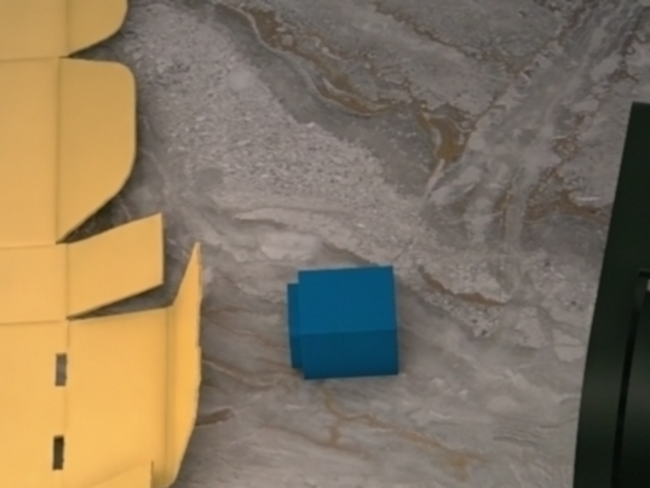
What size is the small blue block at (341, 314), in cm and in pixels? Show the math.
Physical size ≈ 4.4 cm
Edges: (339, 268), (345, 377)
Size in pixels = √((345 − 339)² + (377 − 268)²) = 109 px
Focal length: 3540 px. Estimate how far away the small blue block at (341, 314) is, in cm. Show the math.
Distance from the camera = focal length × physical size / size in pixels = 3540 × 4.4 / 109 = 142.9 cm
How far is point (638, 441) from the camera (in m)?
0.913
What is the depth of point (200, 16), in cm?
153.7
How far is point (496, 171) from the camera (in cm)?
147.7
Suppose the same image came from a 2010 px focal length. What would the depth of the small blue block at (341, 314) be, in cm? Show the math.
Distance from the camera = focal length × physical size / size in pixels = 2010 × 4.4 / 109 = 81.1 cm
